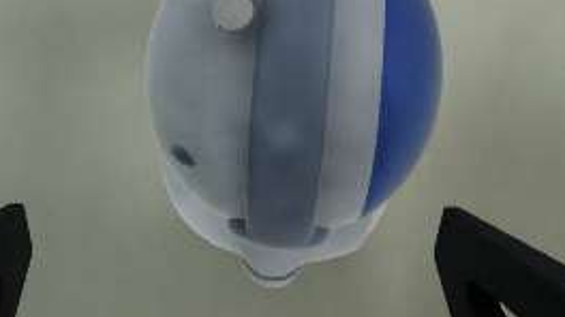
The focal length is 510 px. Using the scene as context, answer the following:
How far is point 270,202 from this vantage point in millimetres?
129

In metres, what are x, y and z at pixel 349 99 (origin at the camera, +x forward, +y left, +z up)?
(0.122, -0.015, 0.014)

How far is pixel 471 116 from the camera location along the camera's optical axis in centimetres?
29.8

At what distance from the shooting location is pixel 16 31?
0.31 meters

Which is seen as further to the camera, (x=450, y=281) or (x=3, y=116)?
(x=3, y=116)

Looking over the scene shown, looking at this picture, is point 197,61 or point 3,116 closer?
point 197,61

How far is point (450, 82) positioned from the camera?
30.1 cm

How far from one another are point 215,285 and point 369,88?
7.86 inches

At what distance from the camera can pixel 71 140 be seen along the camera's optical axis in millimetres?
305

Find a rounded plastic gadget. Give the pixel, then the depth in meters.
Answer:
(272, 86), 0.117 meters

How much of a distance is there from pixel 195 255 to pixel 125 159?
0.07 m

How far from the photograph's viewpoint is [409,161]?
140 millimetres

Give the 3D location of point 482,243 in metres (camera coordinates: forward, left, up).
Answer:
(0.102, -0.035, -0.014)

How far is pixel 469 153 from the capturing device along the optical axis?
0.973 ft

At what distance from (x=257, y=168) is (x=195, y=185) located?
0.03 meters

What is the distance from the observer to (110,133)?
30.5 cm

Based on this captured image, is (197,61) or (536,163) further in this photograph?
(536,163)

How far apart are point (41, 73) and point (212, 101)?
23.5 centimetres
